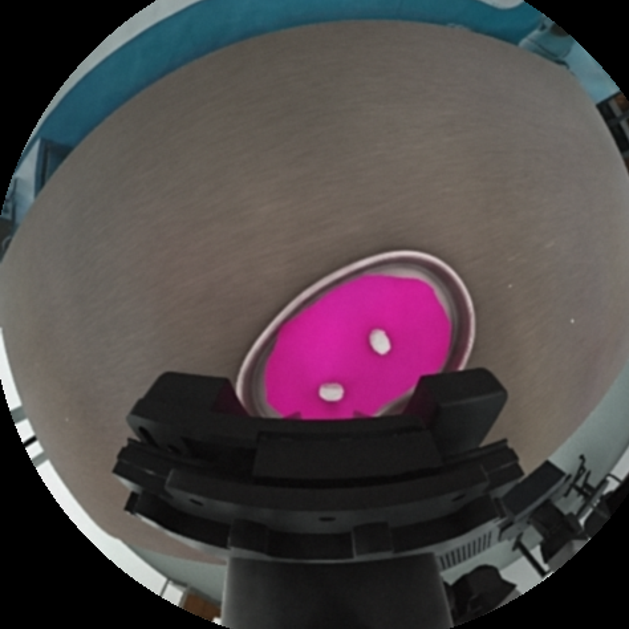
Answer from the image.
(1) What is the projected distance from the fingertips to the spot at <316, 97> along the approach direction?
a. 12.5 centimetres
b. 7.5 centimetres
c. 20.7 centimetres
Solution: a
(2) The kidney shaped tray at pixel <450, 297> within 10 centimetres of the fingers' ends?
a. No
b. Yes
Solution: a
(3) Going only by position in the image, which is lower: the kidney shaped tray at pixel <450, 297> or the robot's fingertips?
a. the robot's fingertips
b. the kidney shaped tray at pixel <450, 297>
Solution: a
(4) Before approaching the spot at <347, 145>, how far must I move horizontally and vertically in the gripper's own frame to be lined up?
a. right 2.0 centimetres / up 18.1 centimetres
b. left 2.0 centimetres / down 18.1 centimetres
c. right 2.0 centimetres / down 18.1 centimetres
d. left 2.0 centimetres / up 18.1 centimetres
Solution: a
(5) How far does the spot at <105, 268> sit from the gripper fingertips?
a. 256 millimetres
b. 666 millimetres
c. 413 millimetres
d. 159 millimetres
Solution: a
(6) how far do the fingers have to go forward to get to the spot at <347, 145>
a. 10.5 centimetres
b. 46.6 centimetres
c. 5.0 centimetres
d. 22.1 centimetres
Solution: a
